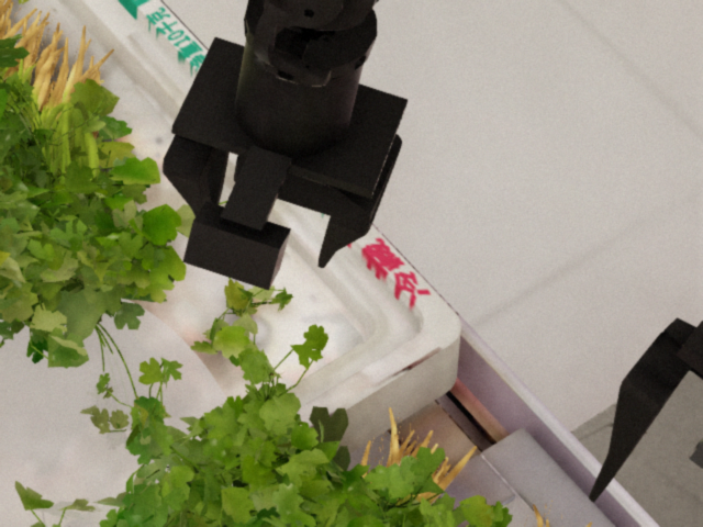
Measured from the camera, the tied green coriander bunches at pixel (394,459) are 1126mm away.
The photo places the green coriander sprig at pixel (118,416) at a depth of 1150mm.
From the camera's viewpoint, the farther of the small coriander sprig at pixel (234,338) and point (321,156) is the small coriander sprig at pixel (234,338).
